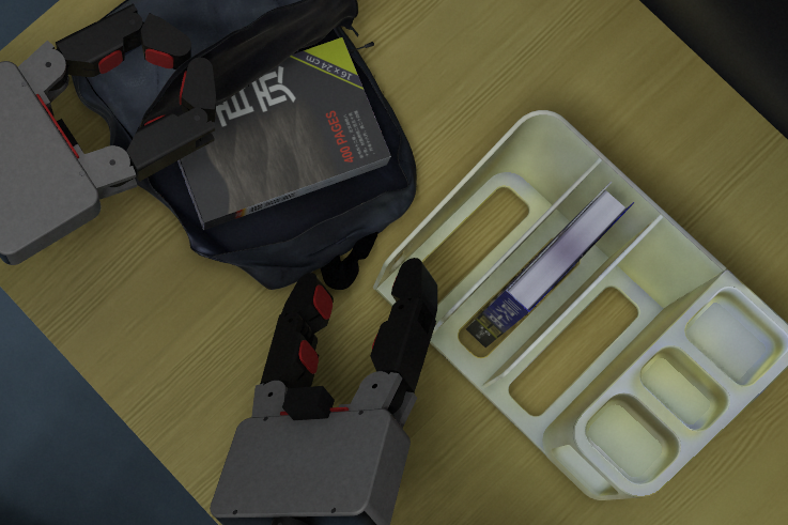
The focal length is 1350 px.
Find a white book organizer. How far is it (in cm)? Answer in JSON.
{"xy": [529, 164], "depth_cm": 157.6}
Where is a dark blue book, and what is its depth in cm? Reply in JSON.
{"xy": [525, 294], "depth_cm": 136.0}
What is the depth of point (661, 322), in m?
1.493
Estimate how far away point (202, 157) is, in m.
1.593
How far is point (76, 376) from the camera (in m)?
2.321
